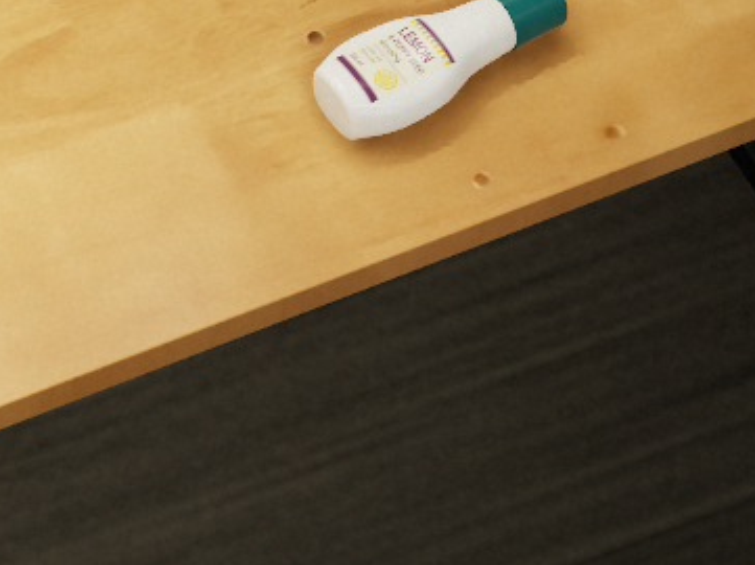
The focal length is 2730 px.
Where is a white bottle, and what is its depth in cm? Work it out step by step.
Location: (436, 53)
Endpoints: (322, 110), (510, 16)
Span in pixels = sqrt((510 - 322)^2 + (110 - 16)^2) = 210 px
Physical span: about 11.7 cm
Distance = focal length * physical span / span in pixels = 2730 * 11.7 / 210 = 152.1 cm
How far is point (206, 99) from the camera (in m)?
1.548
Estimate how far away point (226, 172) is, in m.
1.521
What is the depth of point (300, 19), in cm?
157.3
